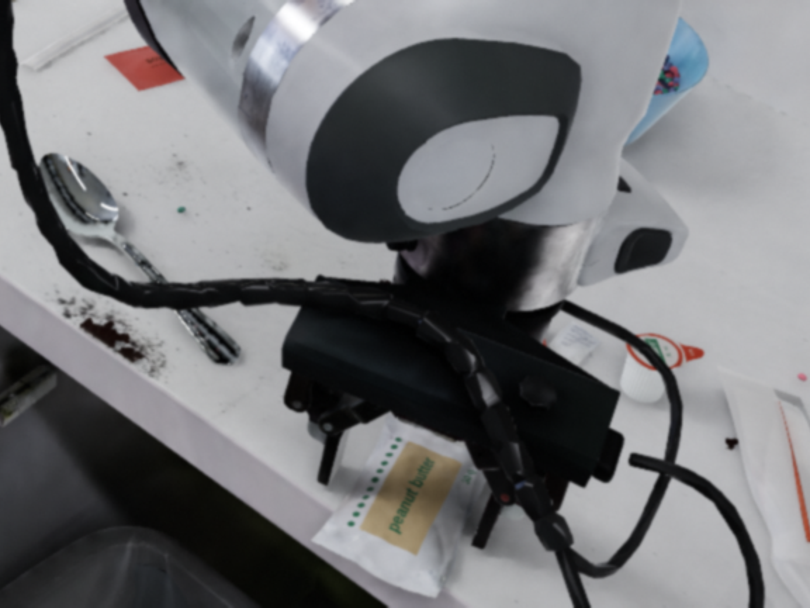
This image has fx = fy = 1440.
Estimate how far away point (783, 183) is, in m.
1.050
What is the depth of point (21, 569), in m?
1.165
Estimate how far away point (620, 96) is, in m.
0.545
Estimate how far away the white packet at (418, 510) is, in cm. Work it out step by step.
Real size ≈ 6.1 cm
Opposite edges: (358, 478), (460, 534)
Apparent size = sqrt((460 - 358)^2 + (534 - 478)^2) = 116 px
Depth = focal length * real size / apparent size = 1440 * 6.1 / 116 = 75.7 cm
